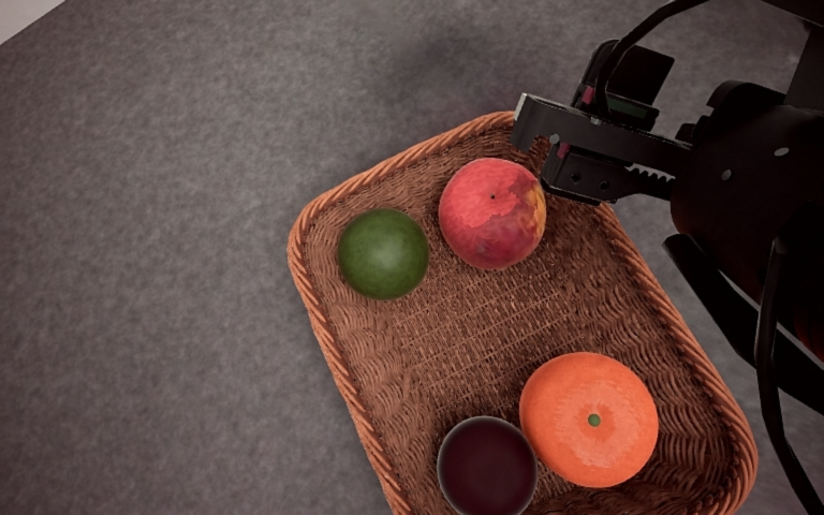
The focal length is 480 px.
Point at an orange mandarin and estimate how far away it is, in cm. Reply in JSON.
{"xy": [591, 431], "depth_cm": 26.8}
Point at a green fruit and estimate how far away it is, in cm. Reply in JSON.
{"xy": [387, 243], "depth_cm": 31.2}
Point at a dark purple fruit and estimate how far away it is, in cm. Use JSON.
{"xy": [473, 451], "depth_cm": 27.5}
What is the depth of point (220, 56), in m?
0.450
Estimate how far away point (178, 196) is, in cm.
41.8
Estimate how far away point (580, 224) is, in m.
0.324
